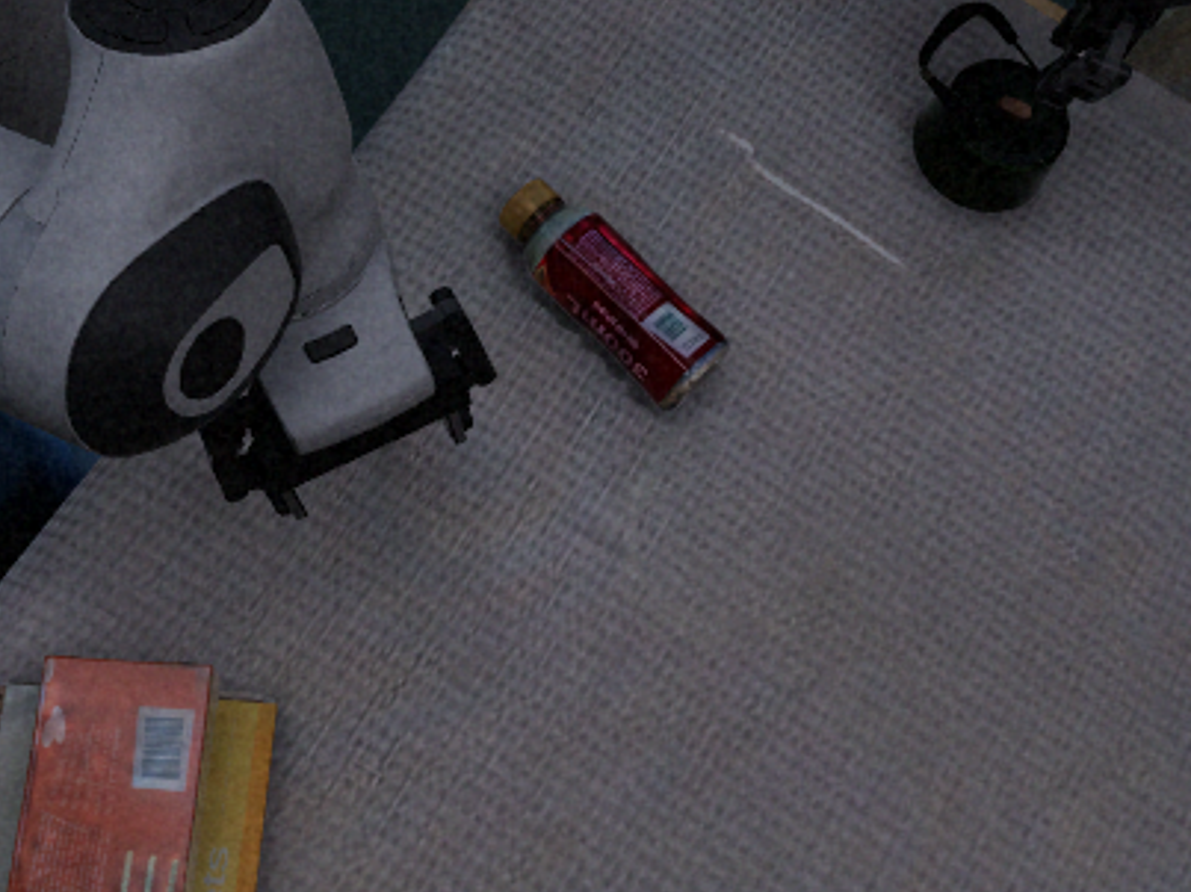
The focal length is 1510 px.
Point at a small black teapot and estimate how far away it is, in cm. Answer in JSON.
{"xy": [994, 187], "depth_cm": 100.4}
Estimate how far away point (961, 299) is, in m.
1.015
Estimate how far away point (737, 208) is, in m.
1.010
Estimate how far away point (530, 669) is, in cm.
89.4
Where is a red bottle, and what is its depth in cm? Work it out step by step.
Pixel: (660, 335)
Edges: (534, 215), (703, 383)
Size in pixels = sqrt((703 - 534)**2 + (383 - 215)**2) = 238 px
Real size ~ 14.8 cm
Distance from the camera = focal length * real size / size in pixels = 1510 * 14.8 / 238 = 93.9 cm
